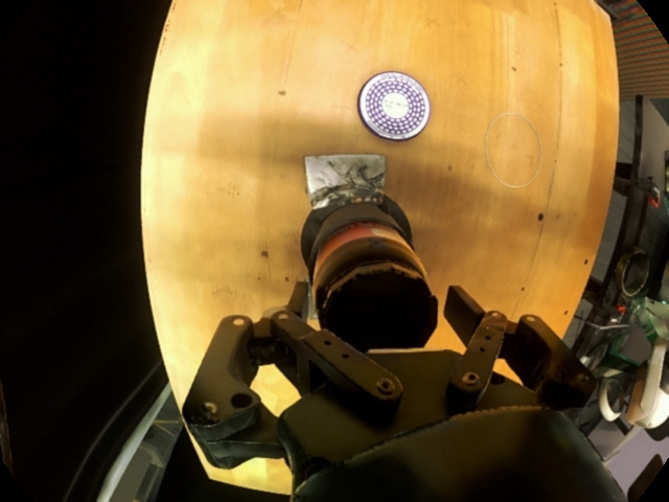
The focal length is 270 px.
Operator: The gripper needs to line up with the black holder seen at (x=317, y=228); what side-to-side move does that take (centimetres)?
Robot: left 4.1 centimetres
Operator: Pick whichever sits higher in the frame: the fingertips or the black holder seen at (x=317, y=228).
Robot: the black holder seen at (x=317, y=228)
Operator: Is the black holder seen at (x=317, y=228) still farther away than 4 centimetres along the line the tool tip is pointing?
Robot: yes
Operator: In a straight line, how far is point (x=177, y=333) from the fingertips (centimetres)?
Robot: 26.7 centimetres
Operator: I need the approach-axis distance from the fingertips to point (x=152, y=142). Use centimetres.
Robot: 8.9 centimetres
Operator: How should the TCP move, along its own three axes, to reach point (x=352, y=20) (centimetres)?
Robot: left 1.0 centimetres; up 22.3 centimetres; forward 8.8 centimetres
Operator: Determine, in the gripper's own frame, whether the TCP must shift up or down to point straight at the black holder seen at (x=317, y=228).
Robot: up
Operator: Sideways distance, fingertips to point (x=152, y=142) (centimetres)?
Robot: left 21.5 centimetres
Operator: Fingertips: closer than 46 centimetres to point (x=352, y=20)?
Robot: yes
